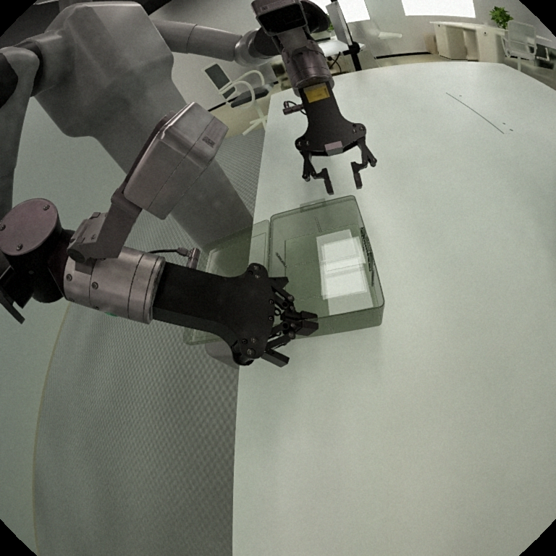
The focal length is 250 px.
1. Is the camera closer to the surface at (247, 276) than to the clear rectangular sheet at (347, 286)? Yes or no?
yes
2. Need to know how much deeper the surface at (318, 7) is than the surface at (31, 247). (Unit: cm) Leave out the unit.
9.4
3. I want to know how far the translucent plate at (338, 252) is from the surface at (31, 202). (Unit: cm) Leave out the unit.
32.6
